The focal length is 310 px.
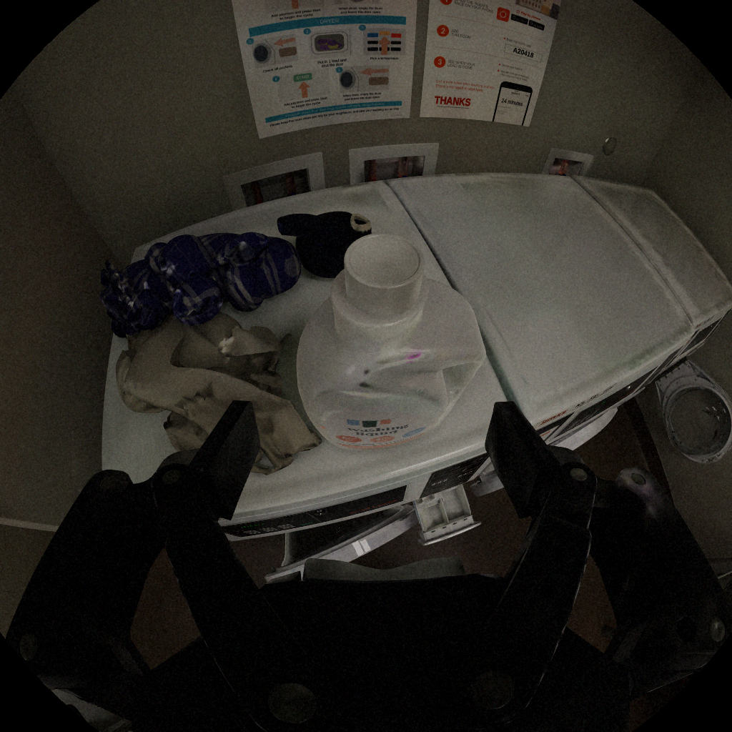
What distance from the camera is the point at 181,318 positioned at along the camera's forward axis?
1.240 ft

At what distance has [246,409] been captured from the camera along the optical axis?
0.098 metres

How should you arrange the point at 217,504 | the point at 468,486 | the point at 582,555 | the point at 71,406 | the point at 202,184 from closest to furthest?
the point at 582,555 < the point at 217,504 < the point at 71,406 < the point at 202,184 < the point at 468,486

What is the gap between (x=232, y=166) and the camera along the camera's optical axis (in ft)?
2.150

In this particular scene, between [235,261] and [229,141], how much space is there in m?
0.477

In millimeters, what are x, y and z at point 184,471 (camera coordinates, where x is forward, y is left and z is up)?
(64, 44, -26)

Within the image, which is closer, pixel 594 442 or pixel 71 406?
pixel 71 406

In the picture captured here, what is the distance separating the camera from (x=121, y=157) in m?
0.486

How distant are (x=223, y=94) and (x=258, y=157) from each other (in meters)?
0.209

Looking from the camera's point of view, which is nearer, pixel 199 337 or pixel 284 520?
pixel 199 337

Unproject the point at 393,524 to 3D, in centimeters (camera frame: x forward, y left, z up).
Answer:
(67.4, -6.5, -37.6)

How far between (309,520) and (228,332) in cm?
34.8

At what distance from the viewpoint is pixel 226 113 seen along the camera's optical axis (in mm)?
518

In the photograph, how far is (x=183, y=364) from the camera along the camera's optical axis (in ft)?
1.227

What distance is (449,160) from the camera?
32.15 inches

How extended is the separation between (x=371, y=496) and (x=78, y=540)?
451mm

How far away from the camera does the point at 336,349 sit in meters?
0.221

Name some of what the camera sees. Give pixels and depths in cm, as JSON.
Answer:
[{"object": "laundry detergent bottle", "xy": [379, 364], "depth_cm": 20.7}, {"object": "blue plaid cloth", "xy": [199, 284], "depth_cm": 38.2}, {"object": "washer door", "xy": [705, 429], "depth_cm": 83.7}]
